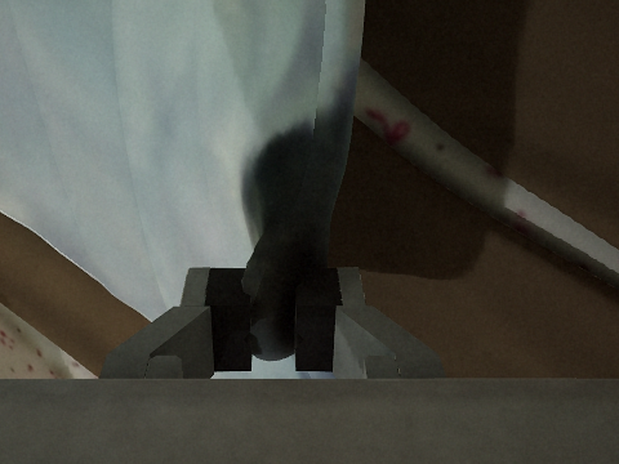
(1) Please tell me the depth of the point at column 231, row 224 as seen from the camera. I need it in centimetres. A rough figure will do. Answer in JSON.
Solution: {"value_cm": 19}
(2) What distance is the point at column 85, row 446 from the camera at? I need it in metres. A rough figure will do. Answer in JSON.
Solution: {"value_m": 0.09}
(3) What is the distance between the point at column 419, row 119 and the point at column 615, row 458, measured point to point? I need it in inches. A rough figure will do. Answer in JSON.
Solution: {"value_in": 7}
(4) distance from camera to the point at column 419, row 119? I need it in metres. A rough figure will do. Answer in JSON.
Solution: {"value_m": 0.25}
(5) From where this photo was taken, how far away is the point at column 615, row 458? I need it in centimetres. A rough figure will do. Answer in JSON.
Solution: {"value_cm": 9}
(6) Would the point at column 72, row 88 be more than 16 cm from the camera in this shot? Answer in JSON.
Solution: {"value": true}
